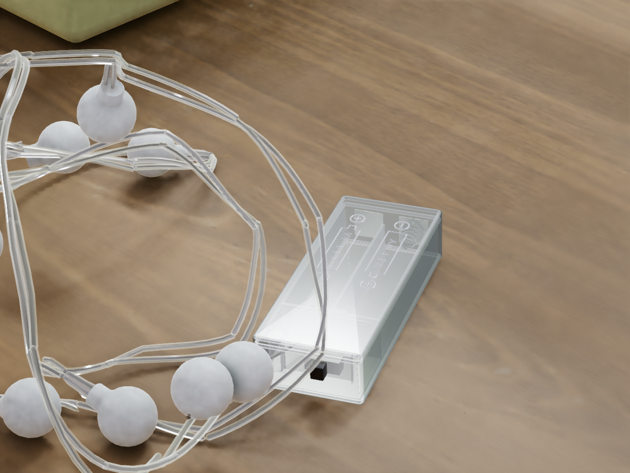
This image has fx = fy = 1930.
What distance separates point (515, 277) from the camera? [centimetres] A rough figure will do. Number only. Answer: 57
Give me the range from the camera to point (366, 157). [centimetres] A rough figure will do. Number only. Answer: 63
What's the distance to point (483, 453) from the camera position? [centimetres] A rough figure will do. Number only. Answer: 50
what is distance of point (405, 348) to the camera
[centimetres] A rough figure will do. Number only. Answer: 54
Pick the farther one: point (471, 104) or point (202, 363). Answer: point (471, 104)
